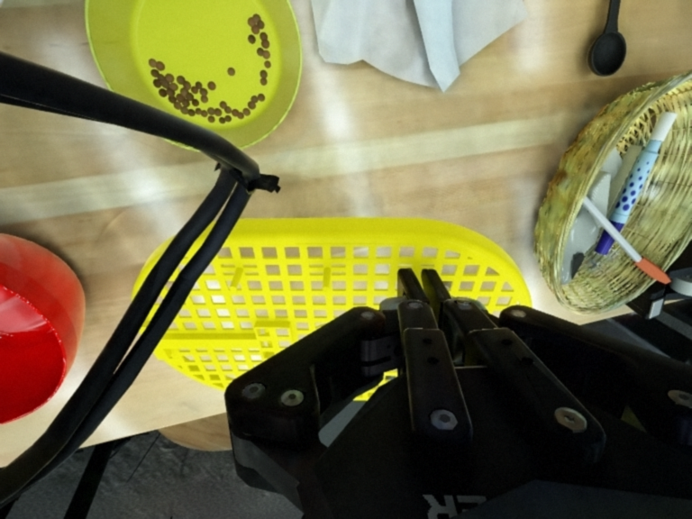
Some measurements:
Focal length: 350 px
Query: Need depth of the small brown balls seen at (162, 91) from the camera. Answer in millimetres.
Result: 244 millimetres.
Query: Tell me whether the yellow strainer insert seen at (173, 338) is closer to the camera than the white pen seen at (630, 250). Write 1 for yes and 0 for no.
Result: 1
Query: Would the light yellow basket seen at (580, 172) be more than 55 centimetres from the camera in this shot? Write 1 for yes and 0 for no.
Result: 0
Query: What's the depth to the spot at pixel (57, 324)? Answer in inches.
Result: 9.0 inches.
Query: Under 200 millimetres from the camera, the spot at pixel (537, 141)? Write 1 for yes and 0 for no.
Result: 0
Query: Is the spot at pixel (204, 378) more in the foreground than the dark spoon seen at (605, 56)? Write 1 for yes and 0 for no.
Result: 1
